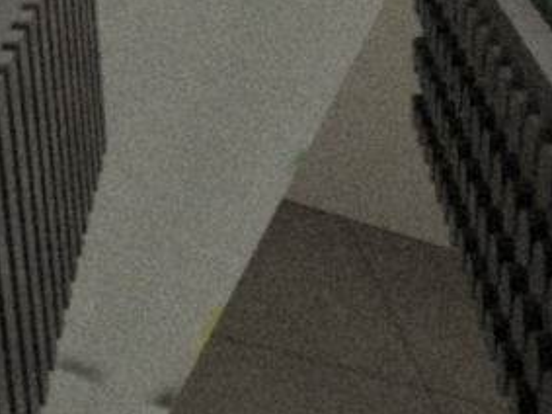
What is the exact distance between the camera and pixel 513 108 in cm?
7.5

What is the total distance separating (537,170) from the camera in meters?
0.070

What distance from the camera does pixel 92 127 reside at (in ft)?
0.373

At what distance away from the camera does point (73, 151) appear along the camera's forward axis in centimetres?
10.1

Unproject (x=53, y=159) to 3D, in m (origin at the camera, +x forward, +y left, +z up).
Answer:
(0.091, 0.015, 0.003)

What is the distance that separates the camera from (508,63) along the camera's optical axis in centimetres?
8.1

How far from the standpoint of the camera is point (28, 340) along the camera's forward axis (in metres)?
0.079

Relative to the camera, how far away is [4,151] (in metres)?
0.073

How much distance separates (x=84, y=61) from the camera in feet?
0.362

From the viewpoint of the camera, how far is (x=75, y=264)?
10.0cm
